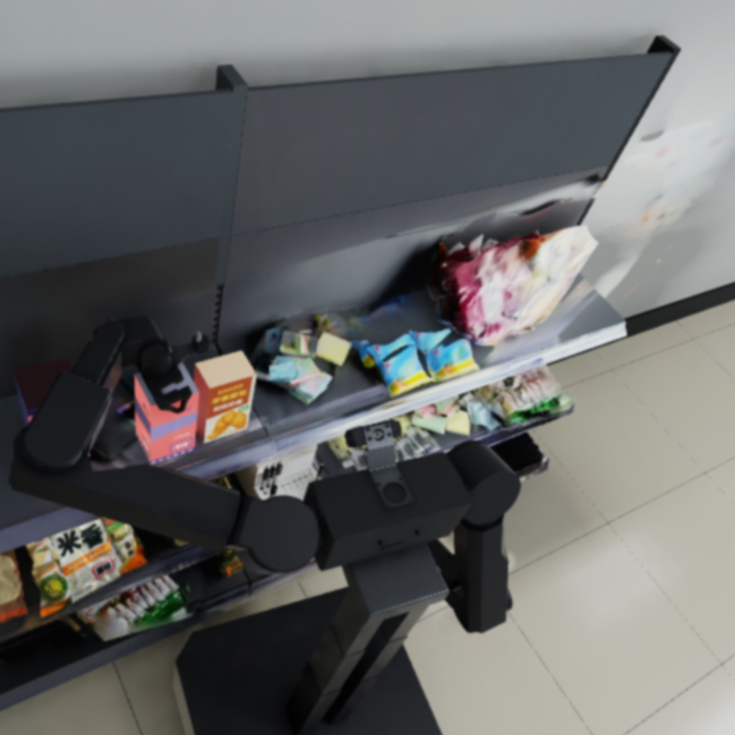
From where this photo was taken, how far away is the baked bread box at [231, 416] in meters? Answer: Maybe 1.55 m.
in the picture how much farther away the snack bag at [473, 304] is than point [378, 15]
Measure in meters. Answer: The snack bag at [473, 304] is 0.50 m farther back.
What is the distance between the baked bread box at [231, 416] and point [378, 15], measured point to point in meters? Answer: That's roughly 0.85 m.
How far off is point [12, 190] from whoever took this picture in meters? Answer: It's 1.20 m away.
Figure out whether point [611, 74] or point [623, 618] is nearer the camera. Answer: Point [611, 74] is the nearer one.
How far away from the viewer does point [445, 304] sit in meters? Answer: The depth is 1.97 m.
Please report the distance between the lens and point [434, 251]. Measure in meters. Answer: I'd say 1.98 m.
How far apart are point [623, 618] and the snack bag at [473, 304] in real space, point to point in meters? Answer: 1.32 m or so.
